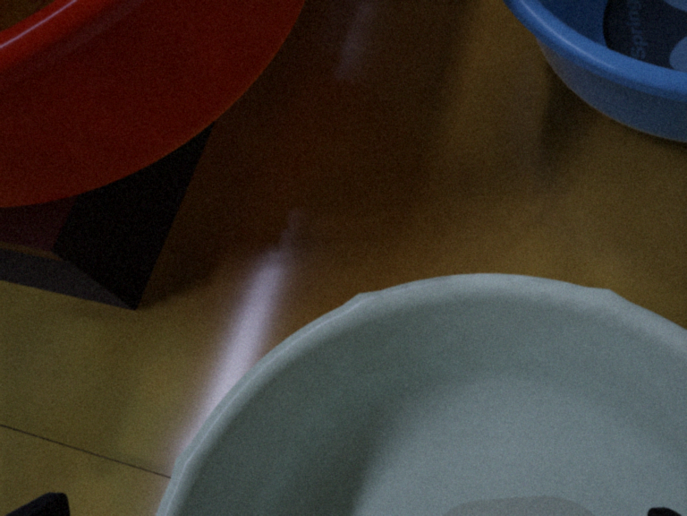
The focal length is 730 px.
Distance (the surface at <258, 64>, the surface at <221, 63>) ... 38mm
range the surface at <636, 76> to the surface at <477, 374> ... 204mm
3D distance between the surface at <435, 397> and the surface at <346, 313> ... 113mm
